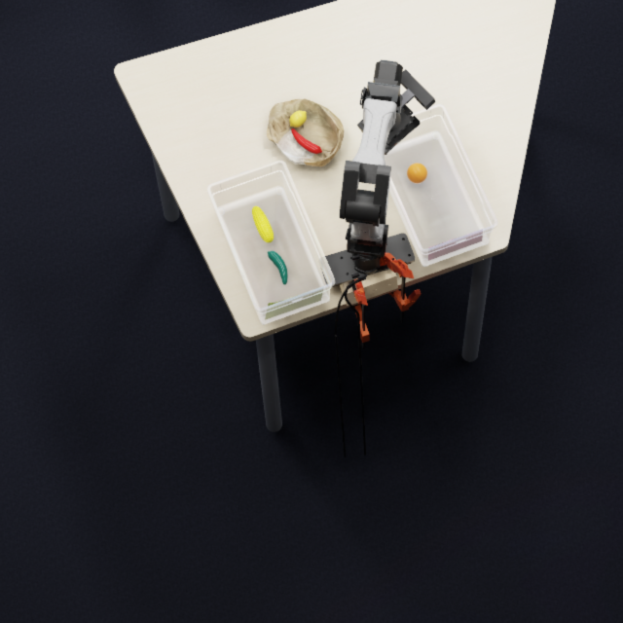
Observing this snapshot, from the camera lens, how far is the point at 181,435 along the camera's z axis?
5.11 meters

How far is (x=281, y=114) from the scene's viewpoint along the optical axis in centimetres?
458.5

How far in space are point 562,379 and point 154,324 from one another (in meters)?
1.03

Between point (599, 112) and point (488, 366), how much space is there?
2.563 ft

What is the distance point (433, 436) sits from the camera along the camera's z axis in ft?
16.72

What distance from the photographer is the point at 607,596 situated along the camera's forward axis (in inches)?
194.15

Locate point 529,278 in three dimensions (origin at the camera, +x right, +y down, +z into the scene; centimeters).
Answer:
(55.4, -8.3, 525.5)

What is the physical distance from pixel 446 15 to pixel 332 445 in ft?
3.63

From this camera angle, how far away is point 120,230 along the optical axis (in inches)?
209.91

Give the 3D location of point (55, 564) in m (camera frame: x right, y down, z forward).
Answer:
(-0.618, 0.611, 4.991)

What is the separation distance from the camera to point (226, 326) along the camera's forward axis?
522.1cm

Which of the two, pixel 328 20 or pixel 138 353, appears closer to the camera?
pixel 328 20

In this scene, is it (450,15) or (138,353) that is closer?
(450,15)

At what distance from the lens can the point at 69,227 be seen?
5.34 m

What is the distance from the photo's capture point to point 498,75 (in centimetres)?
465.4

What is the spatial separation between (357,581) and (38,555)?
0.78 m
